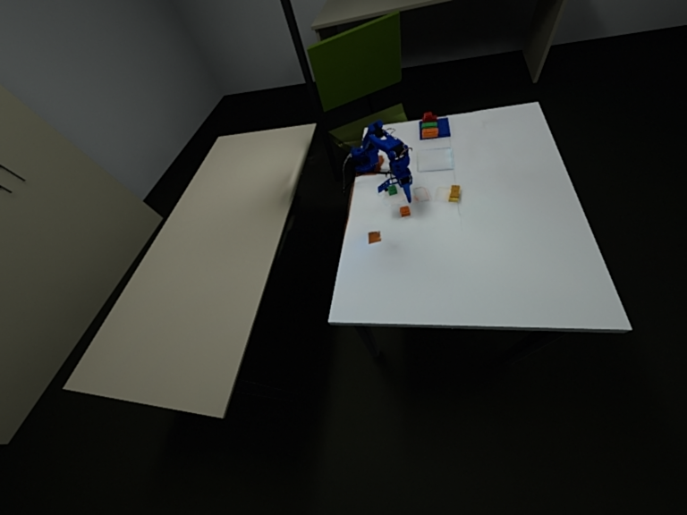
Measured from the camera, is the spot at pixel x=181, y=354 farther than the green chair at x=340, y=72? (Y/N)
N
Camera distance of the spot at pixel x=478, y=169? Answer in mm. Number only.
979
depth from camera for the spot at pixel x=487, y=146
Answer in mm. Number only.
1034
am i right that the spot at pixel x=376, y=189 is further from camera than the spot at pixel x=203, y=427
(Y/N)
N
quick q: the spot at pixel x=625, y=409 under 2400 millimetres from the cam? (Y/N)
Y
